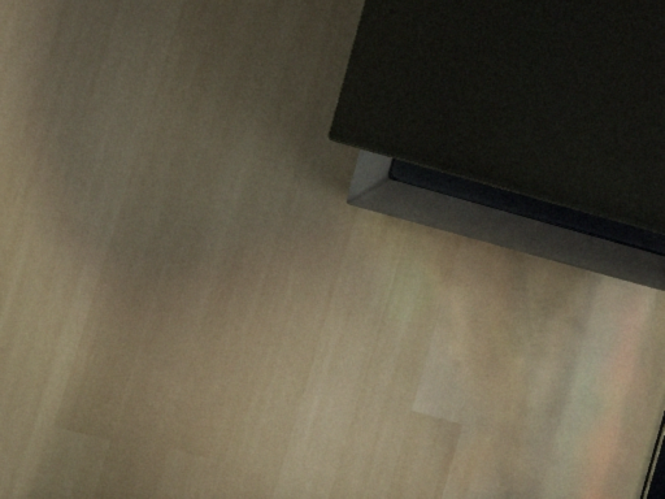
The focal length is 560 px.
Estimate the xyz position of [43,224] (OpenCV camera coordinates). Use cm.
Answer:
(-18.8, -1.6, 36.2)

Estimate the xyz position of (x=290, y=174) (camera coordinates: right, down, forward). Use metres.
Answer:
(-0.029, -0.051, 0.377)

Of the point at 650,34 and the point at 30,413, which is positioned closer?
the point at 650,34

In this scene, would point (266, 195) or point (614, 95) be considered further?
point (266, 195)

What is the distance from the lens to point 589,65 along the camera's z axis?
20.2 centimetres

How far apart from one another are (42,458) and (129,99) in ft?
0.79

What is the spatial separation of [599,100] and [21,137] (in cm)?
33.8

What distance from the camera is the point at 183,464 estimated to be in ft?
1.22

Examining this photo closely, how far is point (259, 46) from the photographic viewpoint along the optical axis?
14.73 inches

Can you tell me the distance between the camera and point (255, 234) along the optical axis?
37.5cm

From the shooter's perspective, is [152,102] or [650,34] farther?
[152,102]

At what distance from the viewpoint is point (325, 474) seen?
1.251 feet

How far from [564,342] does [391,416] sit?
134mm

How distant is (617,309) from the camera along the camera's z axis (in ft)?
1.31

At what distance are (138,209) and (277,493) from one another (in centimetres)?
21.2

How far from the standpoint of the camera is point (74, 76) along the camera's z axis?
0.36 m

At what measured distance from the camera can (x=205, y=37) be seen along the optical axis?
1.216ft

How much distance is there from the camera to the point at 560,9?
201 millimetres

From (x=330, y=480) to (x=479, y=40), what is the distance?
0.30 meters

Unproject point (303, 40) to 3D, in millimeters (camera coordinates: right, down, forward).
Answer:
(-20, -141, 377)

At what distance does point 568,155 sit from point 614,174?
0.02m
